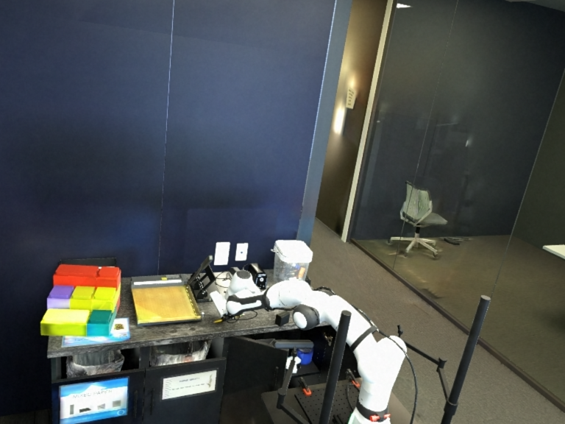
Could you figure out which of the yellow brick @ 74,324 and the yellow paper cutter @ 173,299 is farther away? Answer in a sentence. Between the yellow paper cutter @ 173,299 and the yellow brick @ 74,324, the one that lies farther from the camera is the yellow paper cutter.
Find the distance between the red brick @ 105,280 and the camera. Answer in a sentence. From the look of it, the red brick @ 105,280 is 2.22 metres from the camera.
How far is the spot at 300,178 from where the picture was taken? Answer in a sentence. The spot at 300,178 sits 2.85 metres from the camera.
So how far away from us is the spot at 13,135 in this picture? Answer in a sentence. Looking through the camera, the spot at 13,135 is about 2.17 metres away.
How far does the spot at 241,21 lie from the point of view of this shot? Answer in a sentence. The distance between the lens and the spot at 241,21 is 2.39 metres.
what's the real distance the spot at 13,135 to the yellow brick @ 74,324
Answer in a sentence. The distance separating the spot at 13,135 and the yellow brick @ 74,324 is roughly 0.94 metres.
